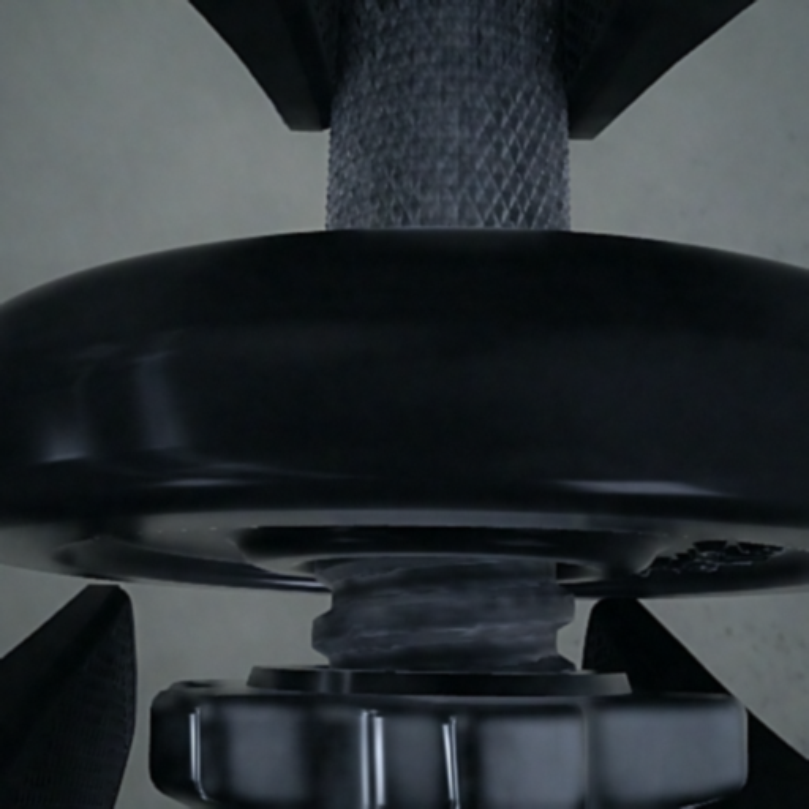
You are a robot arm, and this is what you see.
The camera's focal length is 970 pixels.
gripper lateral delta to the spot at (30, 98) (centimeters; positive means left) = 8.1
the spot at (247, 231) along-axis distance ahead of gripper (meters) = 0.122
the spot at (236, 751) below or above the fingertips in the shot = below
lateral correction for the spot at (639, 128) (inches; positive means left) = -2.4
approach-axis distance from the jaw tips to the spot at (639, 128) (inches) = 5.1
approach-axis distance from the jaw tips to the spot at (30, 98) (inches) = 5.3
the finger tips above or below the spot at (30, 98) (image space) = below
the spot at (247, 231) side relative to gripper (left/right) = left
